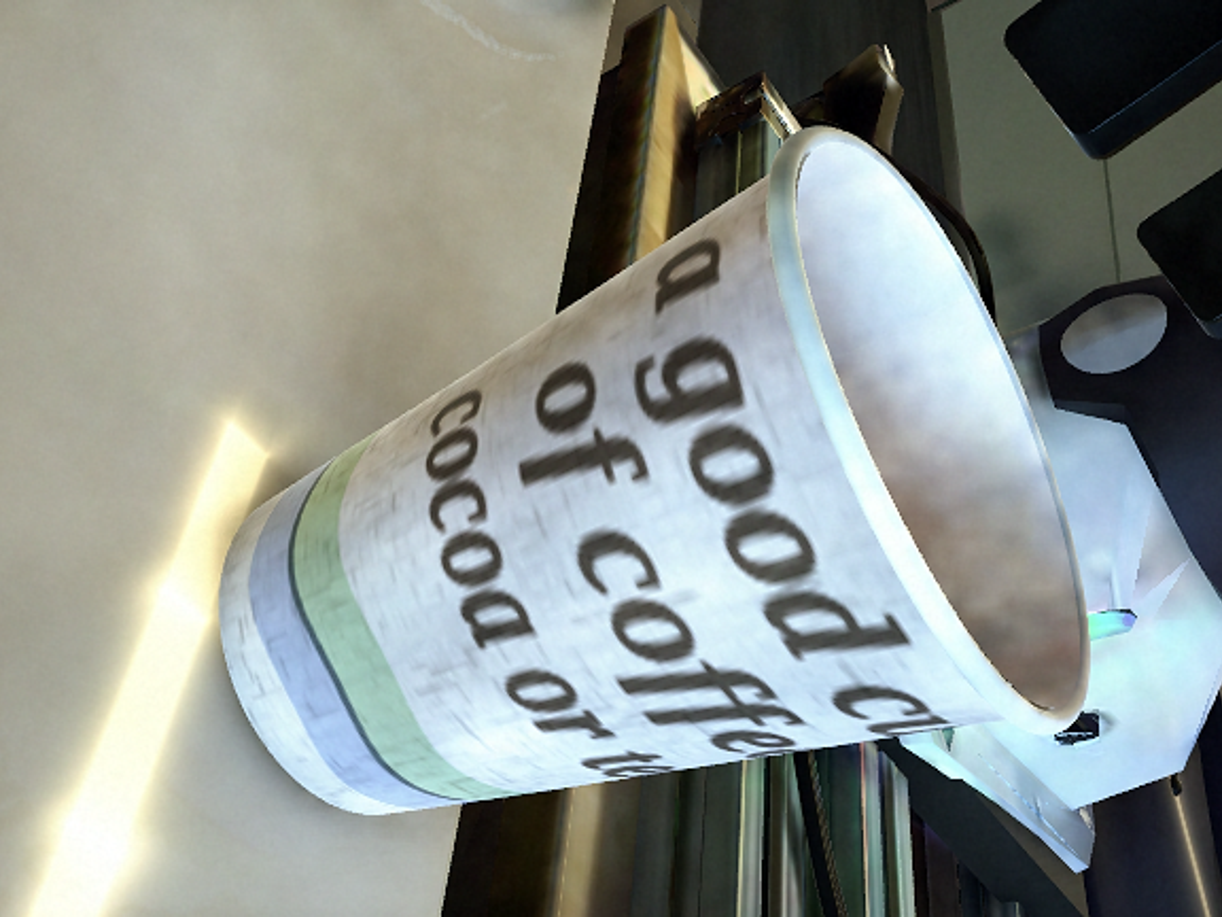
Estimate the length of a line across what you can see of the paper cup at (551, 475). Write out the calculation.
Physical span ≈ 12.7 cm
Endpoints: (252, 511), (1032, 418)
Span in the image = sqrt((1032 - 252)^2 + (511 - 418)^2) = 786 px
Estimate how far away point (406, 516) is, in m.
0.213
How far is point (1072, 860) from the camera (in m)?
0.585
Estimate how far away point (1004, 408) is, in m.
0.240
